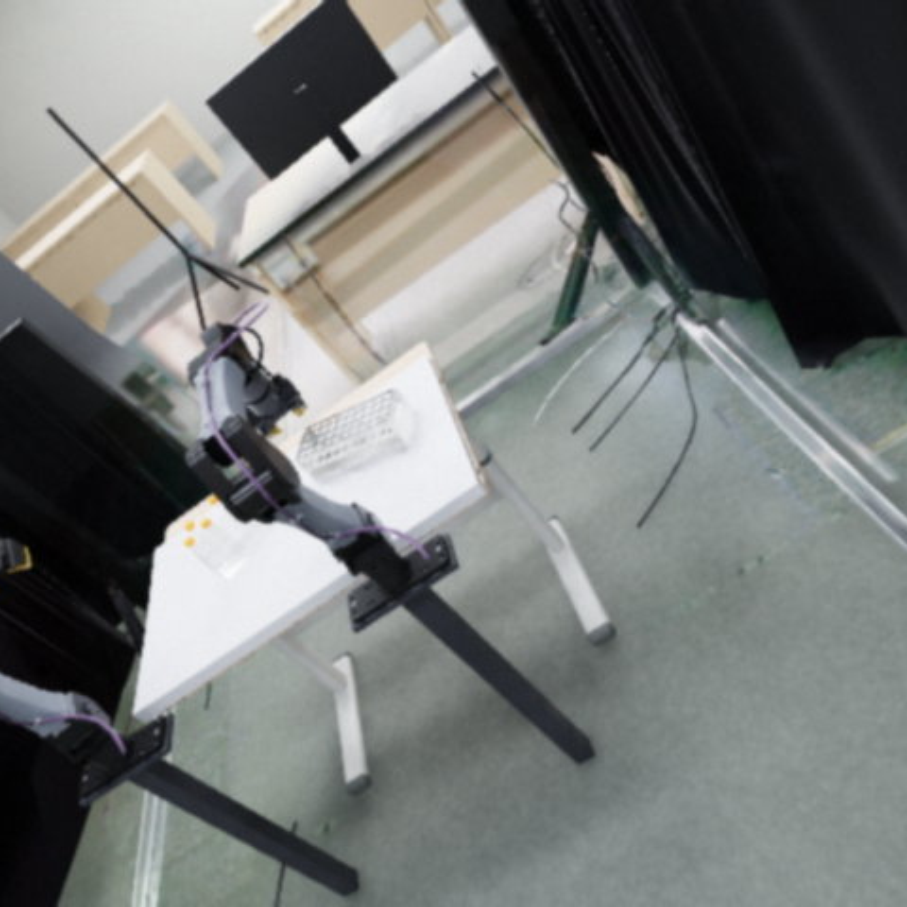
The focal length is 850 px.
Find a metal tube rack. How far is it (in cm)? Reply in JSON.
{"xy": [337, 462], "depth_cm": 176.1}
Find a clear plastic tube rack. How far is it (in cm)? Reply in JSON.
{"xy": [248, 537], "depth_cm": 174.0}
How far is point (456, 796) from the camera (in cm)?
189.9
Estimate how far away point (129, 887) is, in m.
2.336
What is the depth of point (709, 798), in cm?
156.8
